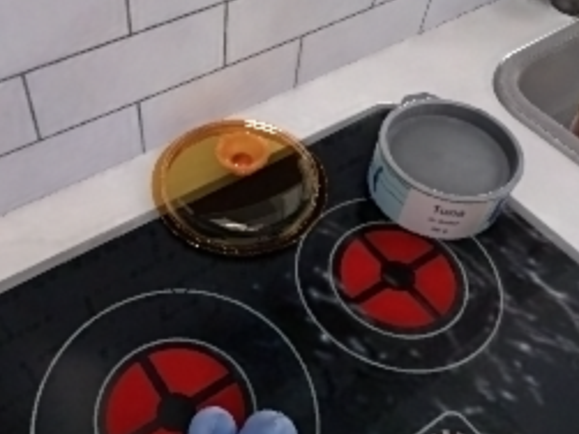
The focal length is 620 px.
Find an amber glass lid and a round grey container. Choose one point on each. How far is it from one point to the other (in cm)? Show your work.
Amber glass lid: pixel (282, 181), depth: about 28.6 cm
Round grey container: pixel (460, 190), depth: about 28.0 cm
Gap in the image plane: about 8.0 cm
Depth gap = 28.6 - 28.0 = 0.6 cm
Total distance = sqrt(gap in the image plane^2 + depth gap^2) = sqrt(8.0^2 + 0.6^2) = 8.0 cm
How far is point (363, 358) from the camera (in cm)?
25.0
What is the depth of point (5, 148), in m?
0.27
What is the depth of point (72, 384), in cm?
24.1
